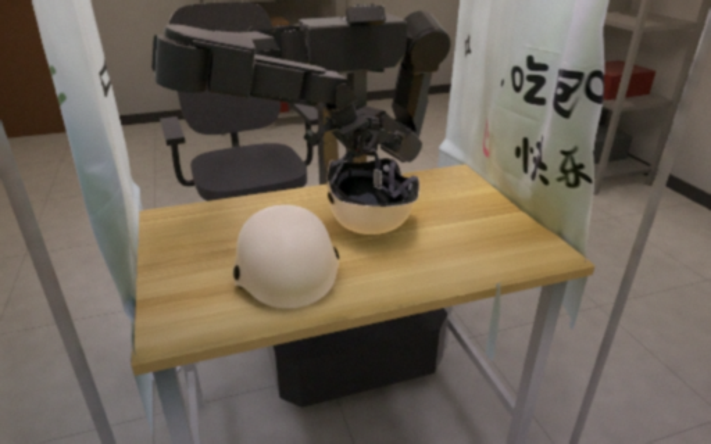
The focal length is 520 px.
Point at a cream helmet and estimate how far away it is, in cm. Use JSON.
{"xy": [277, 260], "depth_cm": 104.6}
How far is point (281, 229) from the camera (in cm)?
107.4
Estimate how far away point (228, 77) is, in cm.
101.1
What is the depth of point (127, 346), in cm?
201.9
